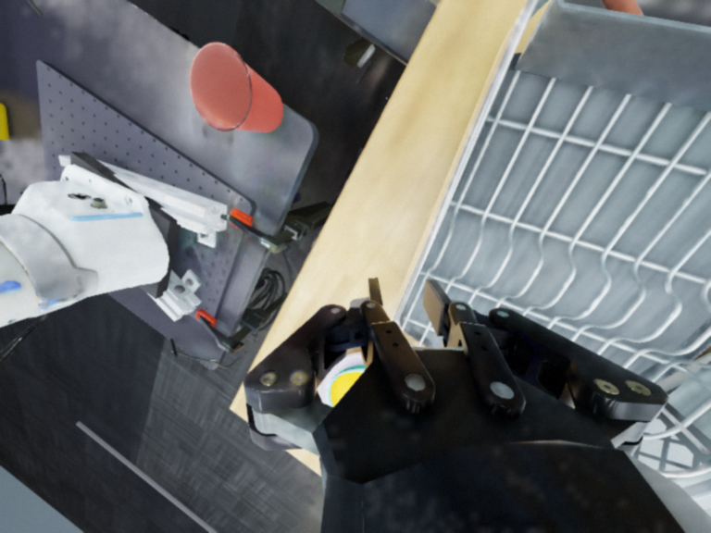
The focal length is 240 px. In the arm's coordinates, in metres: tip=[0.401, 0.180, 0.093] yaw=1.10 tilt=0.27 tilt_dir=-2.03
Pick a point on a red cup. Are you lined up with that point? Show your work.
Red cup: pixel (221, 80)
Spot straight below the gripper: (413, 235)
Error right in the image ~ -0.245 m
Error up in the image ~ 0.183 m
Image right, in the arm's axes = (cos(yaw), sin(yaw)) = (cos(1.10), sin(1.10)) = (0.454, 0.891)
Image up, in the arm's axes = (-sin(yaw), cos(yaw)) = (-0.891, 0.454)
Move = error right * image right + error up * image up = -0.245 * (0.454, 0.891) + 0.183 * (-0.891, 0.454) = (-0.274, -0.135) m
Goal = tip + move = (0.401, 0.180) + (-0.274, -0.135) = (0.127, 0.045) m
Length of the move = sqrt((-0.274)**2 + (-0.135)**2) = 0.305 m
Lined up (within 0.02 m)? 0.305 >= 0.02, so no
